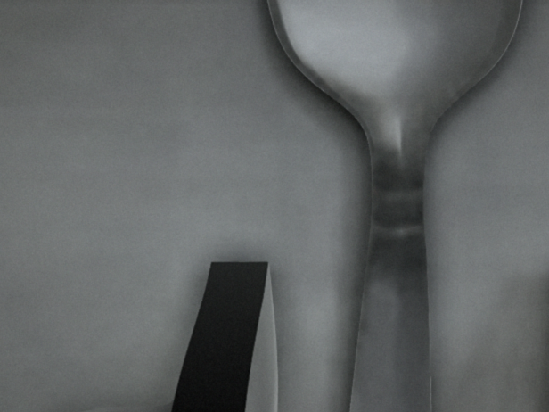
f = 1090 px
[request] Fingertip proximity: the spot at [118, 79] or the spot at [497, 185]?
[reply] The spot at [497, 185]
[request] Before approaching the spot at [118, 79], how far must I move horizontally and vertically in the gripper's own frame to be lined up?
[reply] 3.4 cm left, 2.9 cm up
